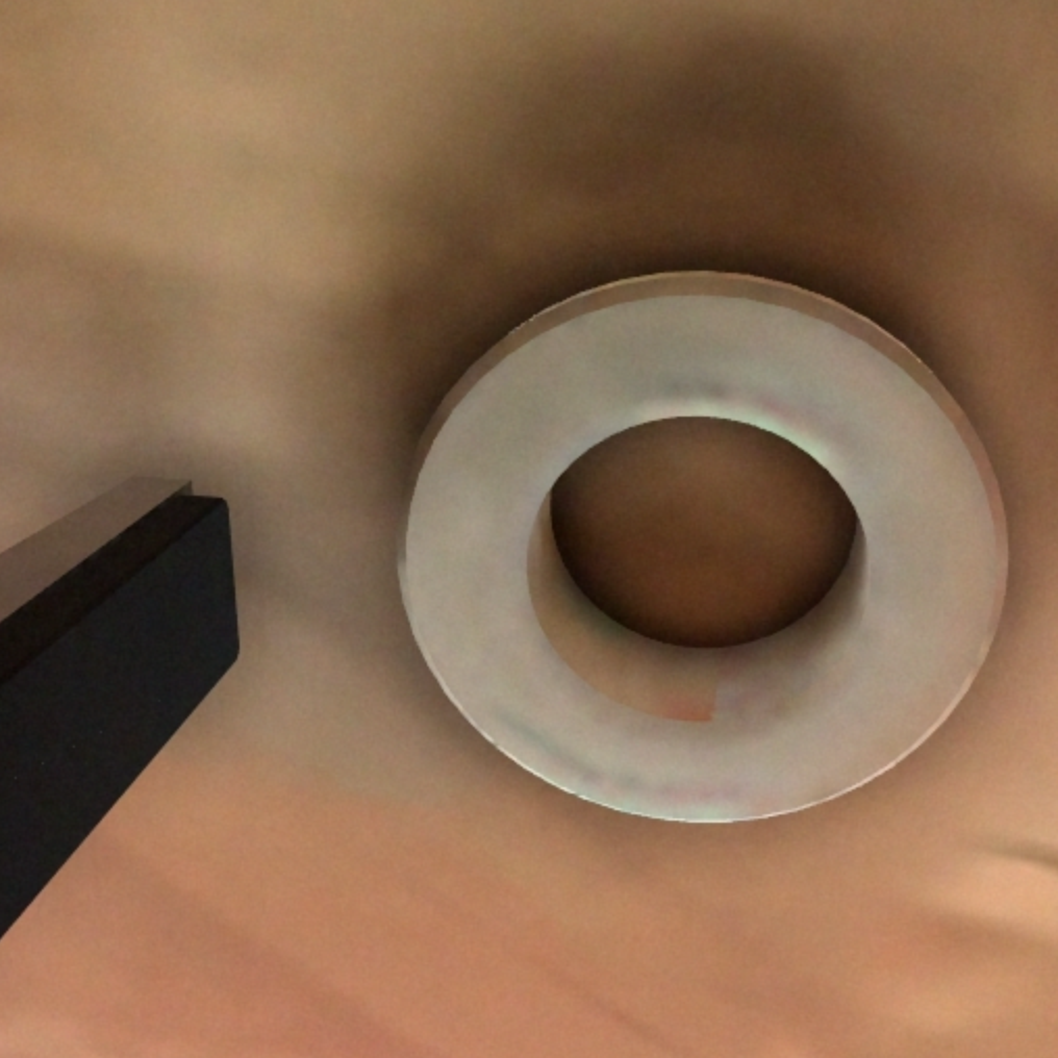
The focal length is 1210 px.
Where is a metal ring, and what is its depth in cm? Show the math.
Location: (788, 707)
Endpoints: (396, 546), (1008, 546)
Apparent span = 1008 − 396 = 612 px
Physical span ≈ 4.0 cm
Distance from the camera = focal length × physical span / apparent span = 1210 × 4.0 / 612 = 7.9 cm
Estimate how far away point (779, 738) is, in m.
0.086
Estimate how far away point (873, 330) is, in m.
0.073
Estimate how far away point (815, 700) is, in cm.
8.5
